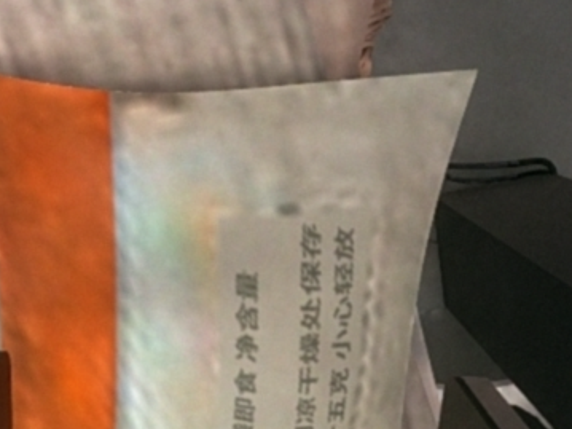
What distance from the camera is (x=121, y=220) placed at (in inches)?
5.65

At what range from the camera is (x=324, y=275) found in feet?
0.487

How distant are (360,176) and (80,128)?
0.184 ft

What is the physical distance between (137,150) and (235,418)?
2.24 inches

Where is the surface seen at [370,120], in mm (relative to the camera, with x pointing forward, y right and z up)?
(150, 16, 18)

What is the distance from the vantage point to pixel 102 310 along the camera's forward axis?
0.476 ft

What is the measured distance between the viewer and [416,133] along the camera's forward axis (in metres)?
0.153

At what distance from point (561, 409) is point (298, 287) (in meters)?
0.521

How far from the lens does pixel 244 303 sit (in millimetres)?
144

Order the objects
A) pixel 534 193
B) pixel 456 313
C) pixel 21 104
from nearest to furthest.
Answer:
1. pixel 21 104
2. pixel 534 193
3. pixel 456 313

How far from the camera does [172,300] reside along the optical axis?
0.143 meters

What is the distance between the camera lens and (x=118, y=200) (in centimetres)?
14.4

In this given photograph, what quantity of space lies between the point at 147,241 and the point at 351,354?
0.156 feet

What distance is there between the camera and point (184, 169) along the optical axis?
0.144 meters

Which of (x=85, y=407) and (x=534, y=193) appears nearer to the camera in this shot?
(x=85, y=407)

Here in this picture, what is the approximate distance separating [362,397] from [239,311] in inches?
1.34

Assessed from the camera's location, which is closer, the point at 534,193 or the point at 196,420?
the point at 196,420

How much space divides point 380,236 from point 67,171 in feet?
0.209

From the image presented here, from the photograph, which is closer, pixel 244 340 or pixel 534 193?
pixel 244 340

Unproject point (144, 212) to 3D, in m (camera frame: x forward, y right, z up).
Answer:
(0.143, -0.028, 0.000)

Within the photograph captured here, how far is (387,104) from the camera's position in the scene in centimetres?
15.1

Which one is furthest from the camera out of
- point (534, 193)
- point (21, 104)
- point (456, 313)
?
point (456, 313)

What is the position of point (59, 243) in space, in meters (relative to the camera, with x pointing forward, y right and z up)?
(0.145, -0.045, -0.006)
